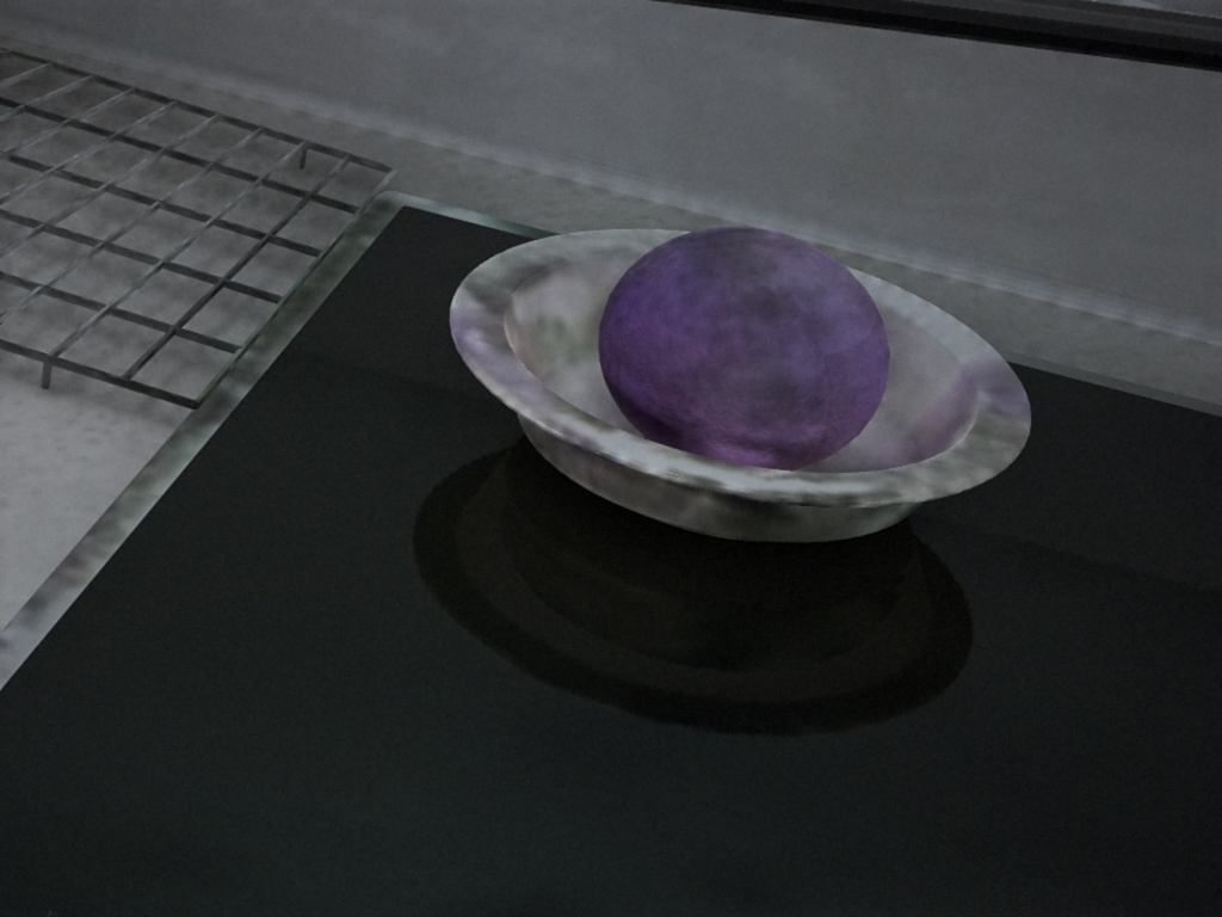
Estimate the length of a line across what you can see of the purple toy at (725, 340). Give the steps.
Actual span ≈ 7.9 cm
Opposite edges: (602, 316), (887, 373)
Span in pixels = √((887 − 602)² + (373 − 316)²) = 291 px
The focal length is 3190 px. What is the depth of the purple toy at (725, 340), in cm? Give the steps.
Distance = focal length × actual span ÷ span in pixels = 3190 × 7.9 ÷ 291 = 86.6 cm
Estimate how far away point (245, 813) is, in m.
0.707
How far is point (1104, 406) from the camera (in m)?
0.978
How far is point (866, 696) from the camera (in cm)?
79.9
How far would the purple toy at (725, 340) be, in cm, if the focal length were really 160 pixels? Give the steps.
Distance = focal length × actual span ÷ span in pixels = 160 × 7.9 ÷ 291 = 4.3 cm
